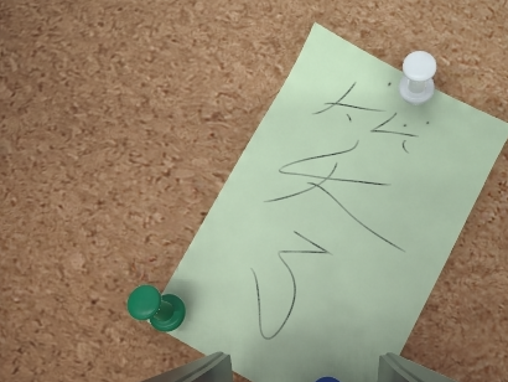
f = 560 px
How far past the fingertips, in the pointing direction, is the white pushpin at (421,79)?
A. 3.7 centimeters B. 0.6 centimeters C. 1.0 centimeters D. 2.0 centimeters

A. 3.7 centimeters

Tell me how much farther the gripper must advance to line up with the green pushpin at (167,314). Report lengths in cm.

1.0 centimeters

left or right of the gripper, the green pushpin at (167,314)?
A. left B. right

A. left

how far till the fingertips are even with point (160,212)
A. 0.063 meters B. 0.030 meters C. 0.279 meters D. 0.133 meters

B. 0.030 meters

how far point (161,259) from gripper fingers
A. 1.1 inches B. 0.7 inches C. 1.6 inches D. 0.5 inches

C. 1.6 inches

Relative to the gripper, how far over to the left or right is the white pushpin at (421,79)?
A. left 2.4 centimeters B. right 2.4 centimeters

B. right 2.4 centimeters

